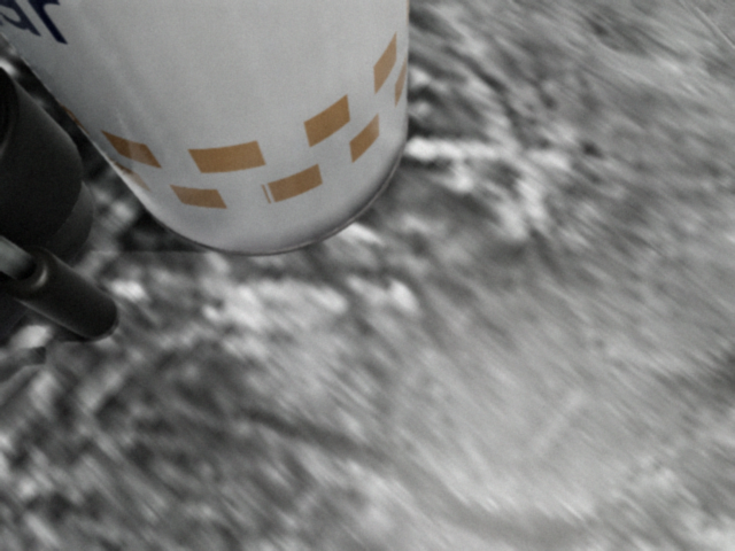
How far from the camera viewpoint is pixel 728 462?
148 mm

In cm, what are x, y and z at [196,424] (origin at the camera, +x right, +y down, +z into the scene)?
(-3.8, 3.3, 15.5)

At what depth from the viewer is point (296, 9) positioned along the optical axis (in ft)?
0.308

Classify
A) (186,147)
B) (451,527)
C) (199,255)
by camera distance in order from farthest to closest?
1. (199,255)
2. (451,527)
3. (186,147)

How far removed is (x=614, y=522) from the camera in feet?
0.475

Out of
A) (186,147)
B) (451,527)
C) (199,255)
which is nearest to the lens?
(186,147)

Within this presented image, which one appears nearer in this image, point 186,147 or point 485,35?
point 186,147

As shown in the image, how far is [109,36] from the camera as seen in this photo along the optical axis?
0.295ft

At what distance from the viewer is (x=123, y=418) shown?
0.156 meters

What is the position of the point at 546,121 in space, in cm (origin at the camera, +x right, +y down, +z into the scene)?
(4.5, -3.9, 17.6)

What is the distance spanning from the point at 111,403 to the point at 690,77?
16.3 cm

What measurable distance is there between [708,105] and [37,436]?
0.180 meters

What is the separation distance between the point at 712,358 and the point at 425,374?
0.064 m

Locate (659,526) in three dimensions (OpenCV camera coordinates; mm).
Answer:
(61, 52, 144)

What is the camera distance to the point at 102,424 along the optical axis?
15.6 centimetres

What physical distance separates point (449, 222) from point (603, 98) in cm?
5.3

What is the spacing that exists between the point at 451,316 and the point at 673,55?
0.092 m

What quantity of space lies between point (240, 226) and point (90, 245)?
0.148ft

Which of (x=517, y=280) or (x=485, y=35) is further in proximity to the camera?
(x=485, y=35)

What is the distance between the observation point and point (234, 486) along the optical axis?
0.150m

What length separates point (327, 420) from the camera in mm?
154

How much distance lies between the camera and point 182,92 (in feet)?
0.334

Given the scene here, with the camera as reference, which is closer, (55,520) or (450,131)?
(55,520)
